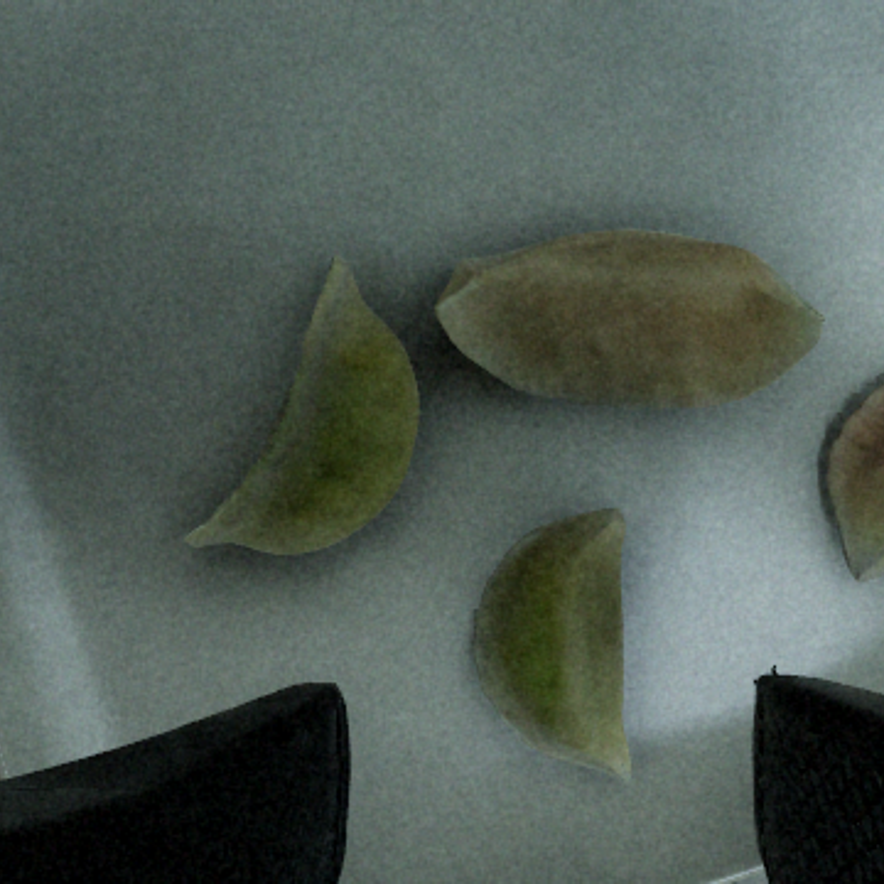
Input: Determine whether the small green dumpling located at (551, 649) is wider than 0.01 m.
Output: Yes
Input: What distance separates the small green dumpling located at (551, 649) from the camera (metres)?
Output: Looking through the camera, the small green dumpling located at (551, 649) is about 0.117 m away.
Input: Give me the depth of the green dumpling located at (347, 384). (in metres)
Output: The camera depth at the green dumpling located at (347, 384) is 0.111 m.
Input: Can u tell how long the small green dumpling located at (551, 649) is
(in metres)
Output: From one end to the other, the small green dumpling located at (551, 649) is roughly 0.044 m.
